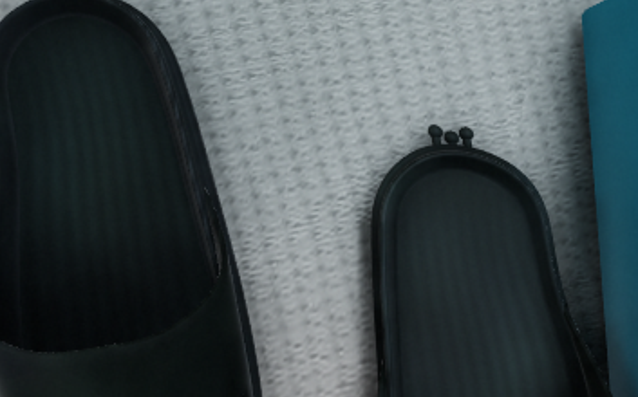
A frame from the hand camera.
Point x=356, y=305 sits 29 cm from the camera.
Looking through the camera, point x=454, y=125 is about 29 cm away.
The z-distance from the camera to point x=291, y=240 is 29 cm.
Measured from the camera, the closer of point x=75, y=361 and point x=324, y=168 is point x=75, y=361.
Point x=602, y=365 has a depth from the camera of 28 cm.
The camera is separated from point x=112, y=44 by 27 cm.
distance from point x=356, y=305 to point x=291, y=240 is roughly 5 cm
